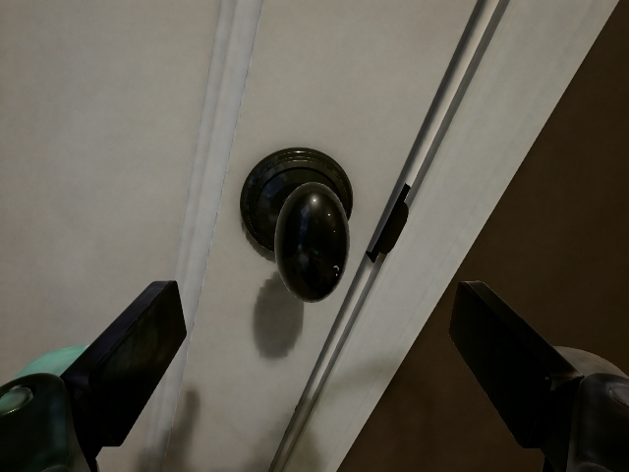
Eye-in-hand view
Question: What distance is there between the spot at pixel (552, 209) and the spot at pixel (523, 163), in metres?
Answer: About 0.052 meters

Question: Could you estimate how far the spot at pixel (257, 306) is from the camera, in metres?
Answer: About 0.210 meters

Question: Please estimate how far the spot at pixel (82, 82) lies from the spot at pixel (510, 264). Report lengths in metres.
Answer: About 0.303 meters

Question: What is the Euclidean distance between the spot at pixel (257, 306) and the spot at pixel (542, 218), in metres?
Answer: About 0.221 meters

